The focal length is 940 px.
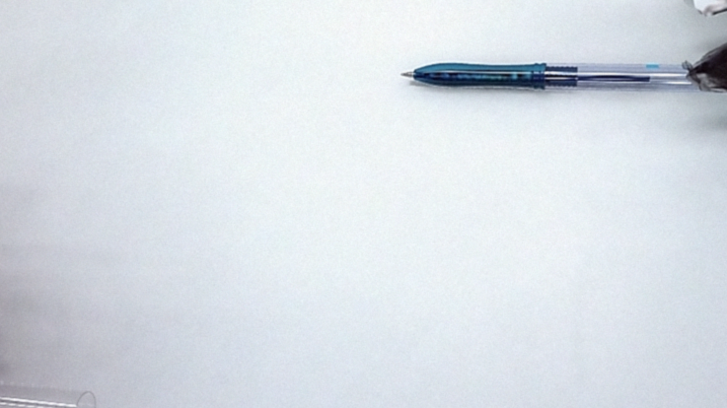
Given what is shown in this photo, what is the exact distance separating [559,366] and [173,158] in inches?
6.73

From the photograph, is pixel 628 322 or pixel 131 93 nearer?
pixel 628 322

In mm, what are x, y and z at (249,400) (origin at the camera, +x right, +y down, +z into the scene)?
(-36, 63, 308)

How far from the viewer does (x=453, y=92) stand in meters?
0.359

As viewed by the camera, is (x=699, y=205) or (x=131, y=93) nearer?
(x=699, y=205)

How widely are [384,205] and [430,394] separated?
74 millimetres

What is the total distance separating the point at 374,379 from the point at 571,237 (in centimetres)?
8.1

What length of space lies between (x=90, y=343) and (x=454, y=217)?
0.433 ft

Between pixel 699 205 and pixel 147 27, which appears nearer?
pixel 699 205

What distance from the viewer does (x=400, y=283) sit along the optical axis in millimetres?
319

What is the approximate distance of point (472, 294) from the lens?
31.0cm

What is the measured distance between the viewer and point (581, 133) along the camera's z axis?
335mm

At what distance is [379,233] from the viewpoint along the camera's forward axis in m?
0.332

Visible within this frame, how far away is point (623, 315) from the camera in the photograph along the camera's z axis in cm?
29.4

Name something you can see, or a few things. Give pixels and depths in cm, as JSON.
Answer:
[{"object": "blue pen", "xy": [573, 75], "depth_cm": 33.8}]

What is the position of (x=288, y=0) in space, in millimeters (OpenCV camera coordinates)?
(-32, -88, 406)

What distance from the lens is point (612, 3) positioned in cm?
36.5

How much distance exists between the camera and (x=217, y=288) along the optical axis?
0.334m
